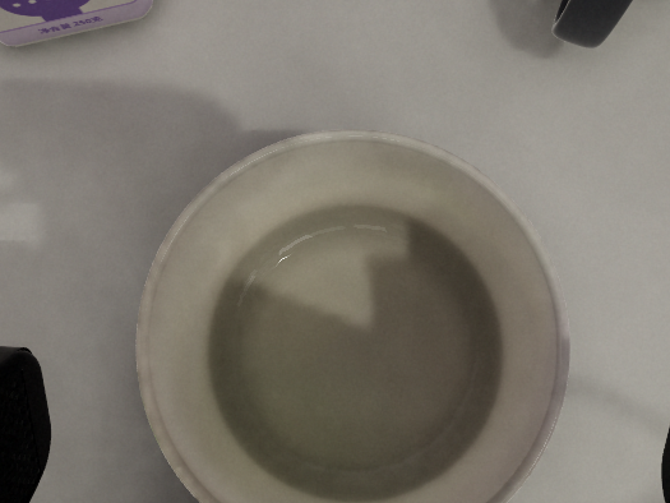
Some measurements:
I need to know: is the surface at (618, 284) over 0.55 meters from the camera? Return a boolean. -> False
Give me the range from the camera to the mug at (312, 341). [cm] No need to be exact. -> About 22 centimeters.
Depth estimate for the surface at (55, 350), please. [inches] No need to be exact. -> The camera is 9 inches from the surface at (55, 350).
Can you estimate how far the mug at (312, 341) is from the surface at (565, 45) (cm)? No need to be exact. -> ~13 centimeters
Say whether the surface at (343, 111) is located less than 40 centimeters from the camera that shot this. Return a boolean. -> True
